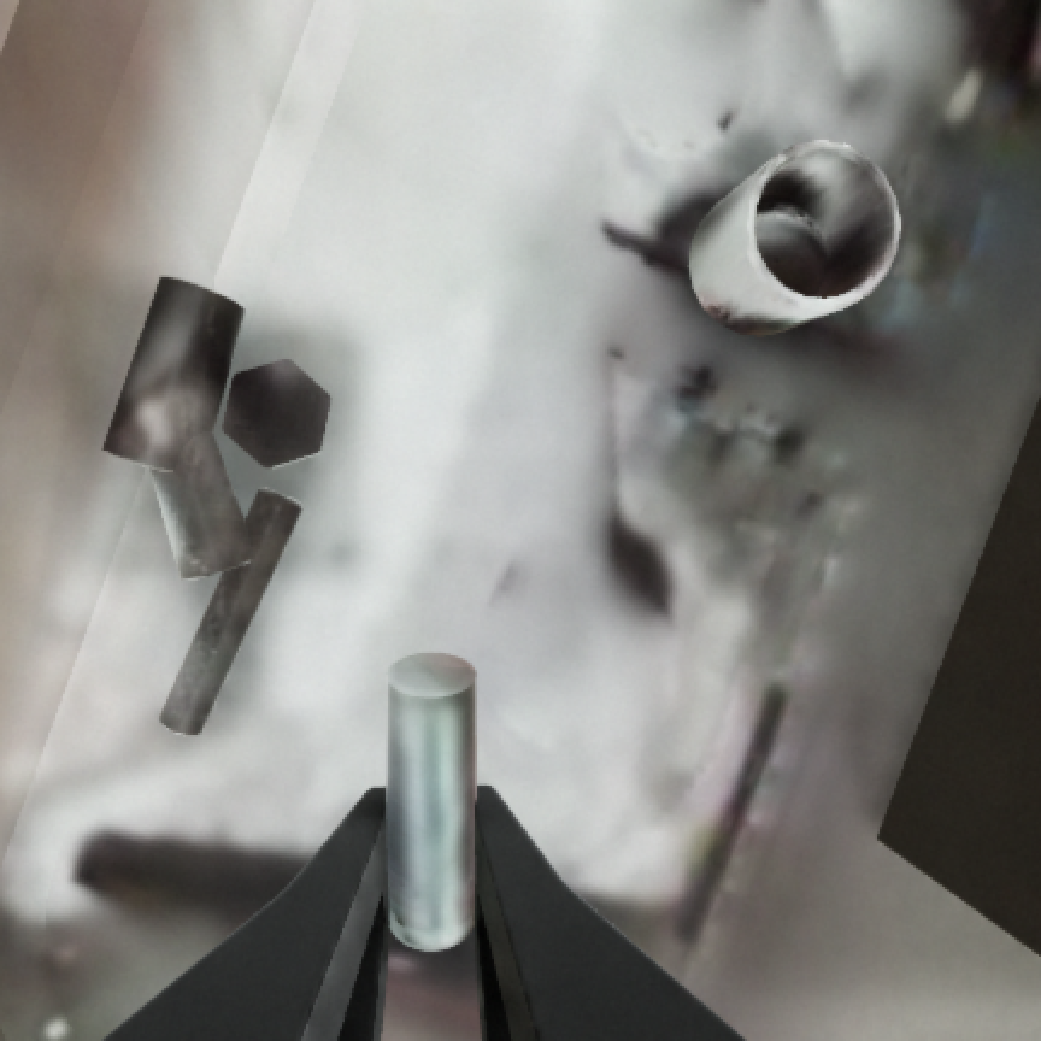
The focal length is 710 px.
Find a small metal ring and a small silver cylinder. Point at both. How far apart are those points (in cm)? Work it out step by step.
Small metal ring: at (791, 266), depth ≈ 13.0 cm
Small silver cylinder: at (413, 750), depth ≈ 9.1 cm
Offset in the image plane ≈ 10.1 cm
Depth offset = 13.0 − 9.1 = 3.9 cm
Distance = √(offset in the image plane² + depth offset²) = √(10.1² + 3.9²) = 10.8 cm
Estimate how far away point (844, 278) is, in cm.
12.3
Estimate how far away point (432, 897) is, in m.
0.097
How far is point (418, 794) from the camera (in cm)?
9.3
